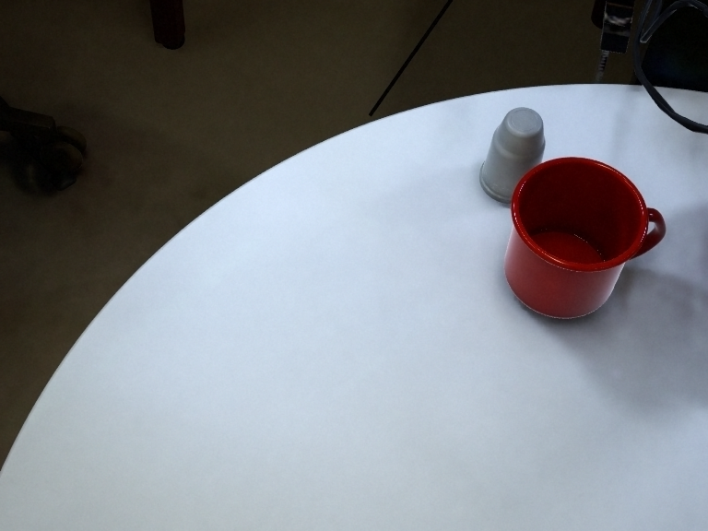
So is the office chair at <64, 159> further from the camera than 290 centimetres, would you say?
no
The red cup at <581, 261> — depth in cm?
88.8 centimetres
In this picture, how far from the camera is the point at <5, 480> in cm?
78.4 centimetres
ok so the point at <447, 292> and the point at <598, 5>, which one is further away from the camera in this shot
the point at <598, 5>
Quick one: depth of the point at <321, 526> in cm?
77.7 centimetres
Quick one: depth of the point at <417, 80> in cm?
193.4 centimetres
